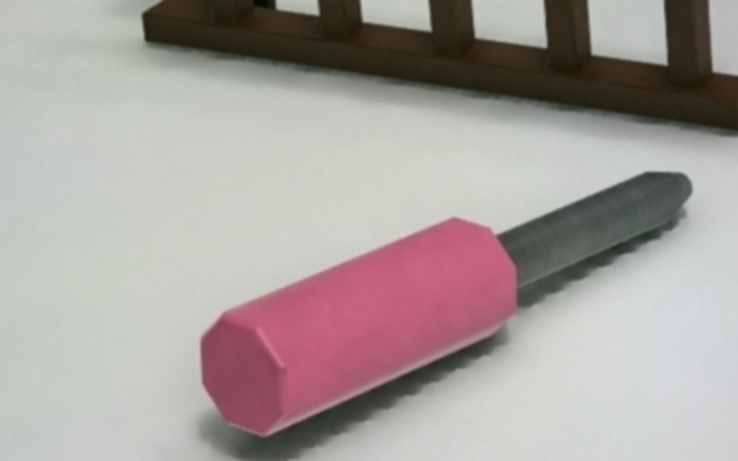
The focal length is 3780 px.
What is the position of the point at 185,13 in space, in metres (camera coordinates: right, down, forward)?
(-0.023, -0.027, 0.475)

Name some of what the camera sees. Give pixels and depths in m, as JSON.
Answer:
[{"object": "ladder", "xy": [682, 85], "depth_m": 0.439}]

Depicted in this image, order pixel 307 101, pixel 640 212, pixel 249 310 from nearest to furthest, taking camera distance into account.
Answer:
pixel 249 310 < pixel 640 212 < pixel 307 101

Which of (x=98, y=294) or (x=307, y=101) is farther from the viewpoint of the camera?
(x=307, y=101)

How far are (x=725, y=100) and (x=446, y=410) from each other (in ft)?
0.233

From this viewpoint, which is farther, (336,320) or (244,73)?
(244,73)

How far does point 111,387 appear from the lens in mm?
393

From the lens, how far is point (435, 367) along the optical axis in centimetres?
39.0

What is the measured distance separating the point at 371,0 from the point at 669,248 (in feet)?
0.285

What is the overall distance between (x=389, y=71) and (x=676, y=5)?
0.041 m

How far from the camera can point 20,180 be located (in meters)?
0.443

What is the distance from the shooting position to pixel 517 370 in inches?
15.27

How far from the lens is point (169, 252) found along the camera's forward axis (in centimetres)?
42.1

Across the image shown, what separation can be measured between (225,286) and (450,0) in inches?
2.27

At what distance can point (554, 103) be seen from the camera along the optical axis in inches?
17.64

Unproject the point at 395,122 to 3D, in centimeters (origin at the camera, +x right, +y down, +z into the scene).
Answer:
(0.3, -1.3, 44.9)

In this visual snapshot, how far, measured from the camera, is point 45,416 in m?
0.388

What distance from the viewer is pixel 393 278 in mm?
380
